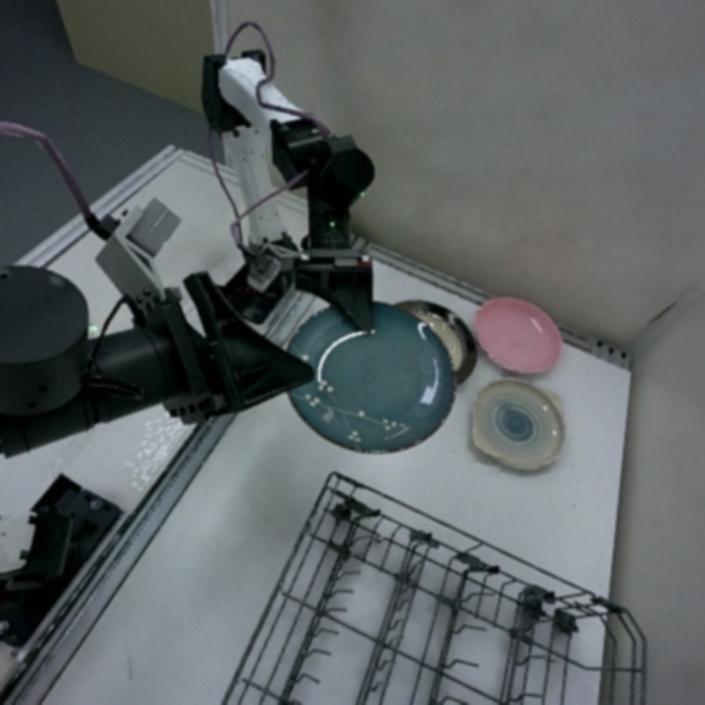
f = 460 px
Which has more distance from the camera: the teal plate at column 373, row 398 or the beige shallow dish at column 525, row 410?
The beige shallow dish

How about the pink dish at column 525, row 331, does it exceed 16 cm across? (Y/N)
Y

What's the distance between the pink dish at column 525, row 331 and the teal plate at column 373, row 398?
61.5 cm

